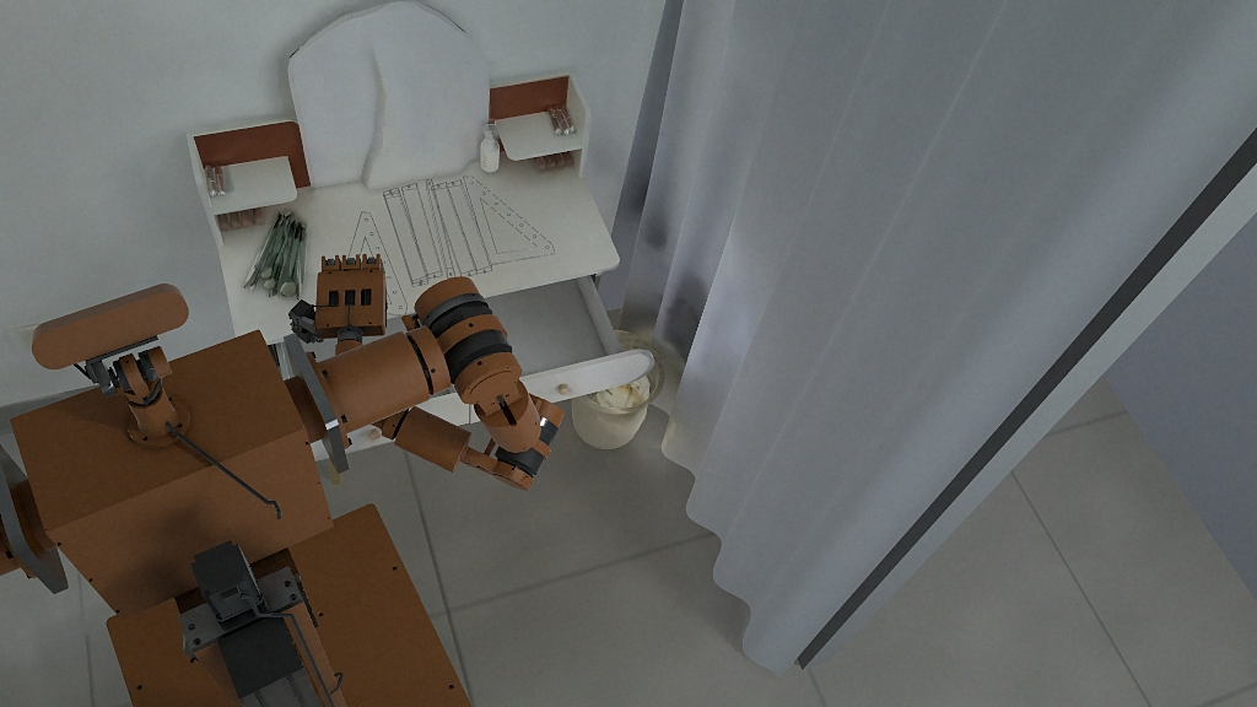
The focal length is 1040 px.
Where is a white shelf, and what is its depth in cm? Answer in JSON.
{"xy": [539, 133], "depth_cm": 227.9}
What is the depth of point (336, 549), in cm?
225.0
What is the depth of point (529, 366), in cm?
219.4
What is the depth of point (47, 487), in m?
1.165
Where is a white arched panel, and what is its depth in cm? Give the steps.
Location: (351, 71)
Endpoints: (295, 112), (488, 72)
Apparent size = √((488 − 295)² + (112 − 72)²) = 197 px
Physical size ≈ 39.6 cm
Depth = focal length × physical size / apparent size = 1040 × 39.6 / 197 = 209.1 cm
